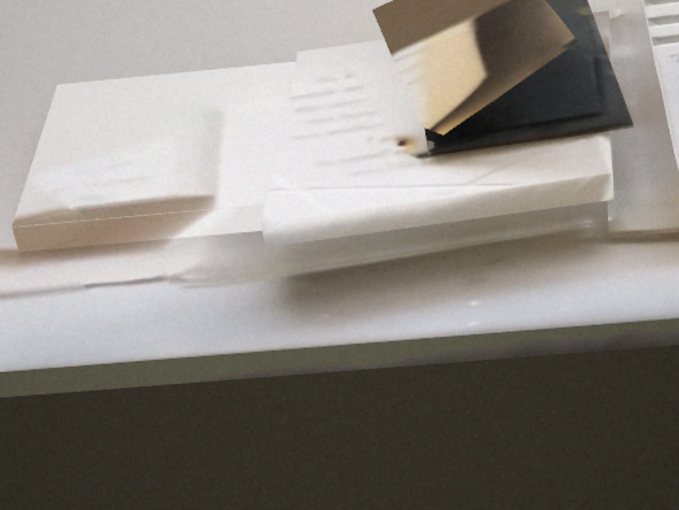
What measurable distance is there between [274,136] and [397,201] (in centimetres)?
14.9

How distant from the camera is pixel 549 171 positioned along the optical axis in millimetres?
1505

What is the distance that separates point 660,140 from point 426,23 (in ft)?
0.592

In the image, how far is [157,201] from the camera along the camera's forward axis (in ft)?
5.171

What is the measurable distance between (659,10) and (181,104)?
32.3 cm

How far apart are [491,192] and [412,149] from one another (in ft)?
0.250

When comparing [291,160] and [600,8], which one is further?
[600,8]

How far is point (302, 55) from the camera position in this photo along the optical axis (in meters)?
1.676

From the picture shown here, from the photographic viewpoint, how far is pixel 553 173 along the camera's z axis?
59.14 inches

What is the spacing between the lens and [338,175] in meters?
1.535

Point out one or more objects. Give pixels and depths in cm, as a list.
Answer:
- white plaque (199, 152): 161.7 cm

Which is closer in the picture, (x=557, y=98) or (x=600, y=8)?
(x=557, y=98)

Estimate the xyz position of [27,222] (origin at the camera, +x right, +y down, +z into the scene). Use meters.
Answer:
(-0.196, -0.021, 1.581)

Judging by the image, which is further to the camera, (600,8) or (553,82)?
(600,8)

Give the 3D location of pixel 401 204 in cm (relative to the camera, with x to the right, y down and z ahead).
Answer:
(3.7, -3.0, 149.6)

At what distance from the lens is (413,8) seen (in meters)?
1.669

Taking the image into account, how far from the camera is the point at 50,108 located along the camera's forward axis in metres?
1.693

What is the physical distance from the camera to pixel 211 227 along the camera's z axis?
1.568 metres
